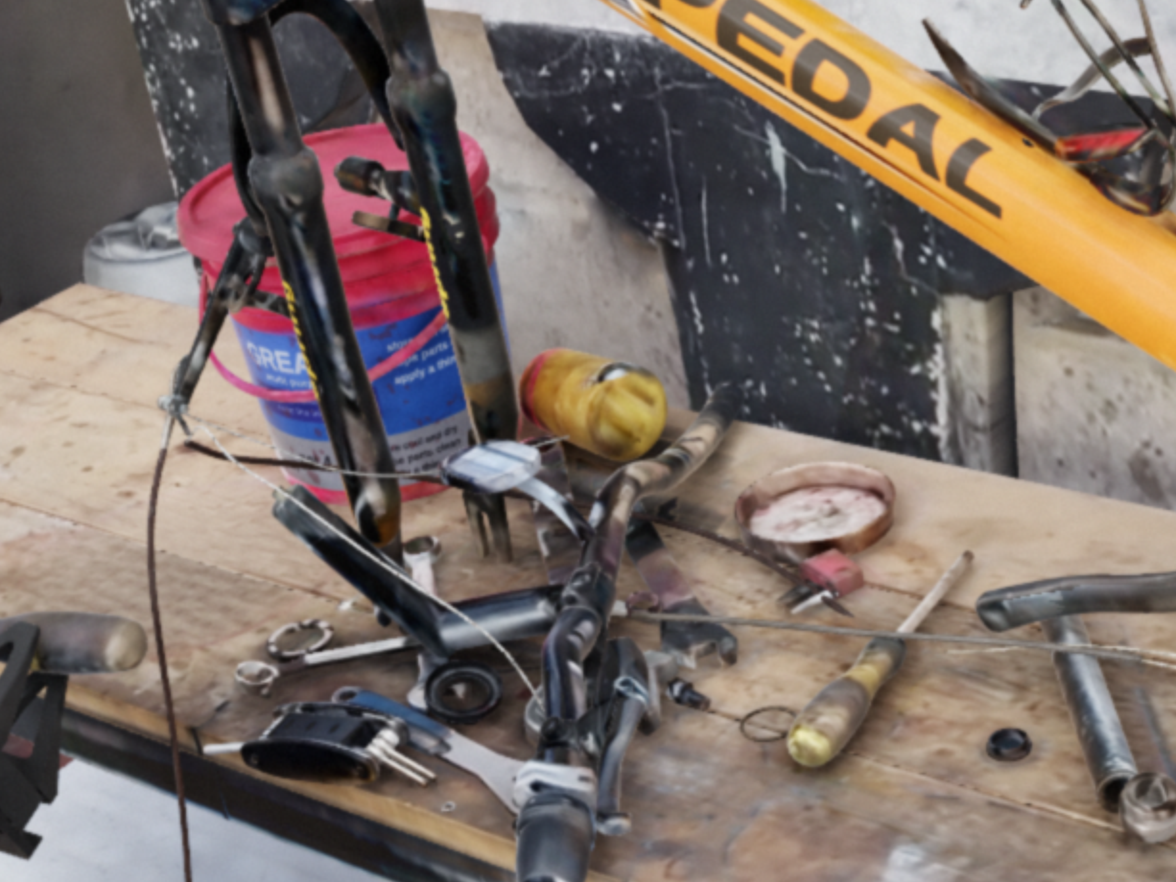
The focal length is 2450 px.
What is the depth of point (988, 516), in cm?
151.3
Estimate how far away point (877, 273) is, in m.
1.633
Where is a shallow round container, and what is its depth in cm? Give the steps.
Pixel: (783, 526)
Edge pixels: (736, 521), (893, 502)
Size in pixels = √((893 - 736)² + (521 - 502)²) = 158 px
Real size ≈ 9.9 cm
Depth = focal length · real size / size in pixels = 2450 · 9.9 / 158 = 153.5 cm
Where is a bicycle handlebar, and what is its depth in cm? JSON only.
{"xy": [553, 829], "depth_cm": 123.0}
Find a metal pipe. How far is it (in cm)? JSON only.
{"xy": [1157, 815], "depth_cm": 119.0}
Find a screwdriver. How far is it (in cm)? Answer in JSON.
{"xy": [79, 652], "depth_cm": 130.2}
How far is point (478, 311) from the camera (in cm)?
143.2
